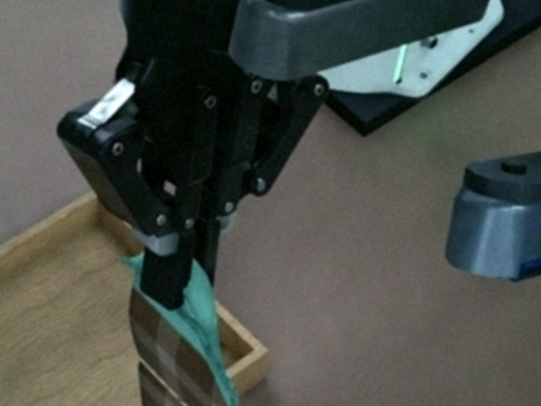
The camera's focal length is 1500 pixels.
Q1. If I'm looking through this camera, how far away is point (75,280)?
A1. 1.31 meters

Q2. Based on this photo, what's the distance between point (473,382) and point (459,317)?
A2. 0.07 meters

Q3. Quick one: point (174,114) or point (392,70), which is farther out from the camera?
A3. Point (392,70)

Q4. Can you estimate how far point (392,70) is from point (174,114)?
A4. 0.86 meters

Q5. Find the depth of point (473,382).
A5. 1.26 meters

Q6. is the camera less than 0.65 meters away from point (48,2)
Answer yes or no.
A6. No

